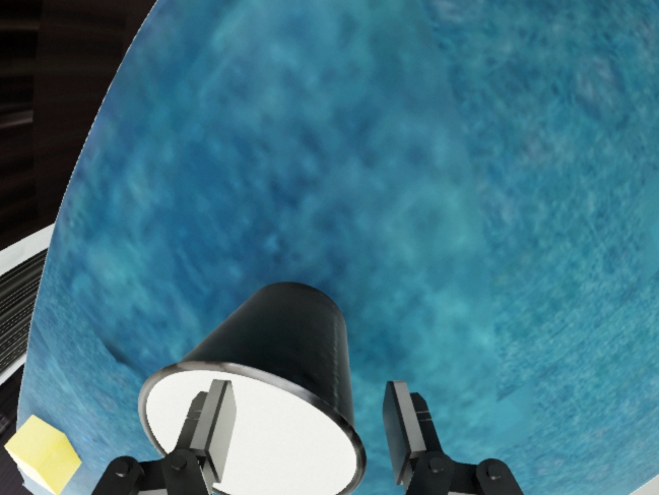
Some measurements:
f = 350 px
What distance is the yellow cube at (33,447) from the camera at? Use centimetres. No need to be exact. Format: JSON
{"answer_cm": 28}
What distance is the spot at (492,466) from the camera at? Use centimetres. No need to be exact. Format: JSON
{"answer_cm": 9}
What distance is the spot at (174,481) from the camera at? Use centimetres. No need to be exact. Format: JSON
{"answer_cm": 8}
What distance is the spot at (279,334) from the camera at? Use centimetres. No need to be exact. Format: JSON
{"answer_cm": 13}
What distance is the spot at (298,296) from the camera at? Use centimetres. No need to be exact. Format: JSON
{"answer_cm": 17}
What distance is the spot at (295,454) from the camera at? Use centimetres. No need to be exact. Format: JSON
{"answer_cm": 15}
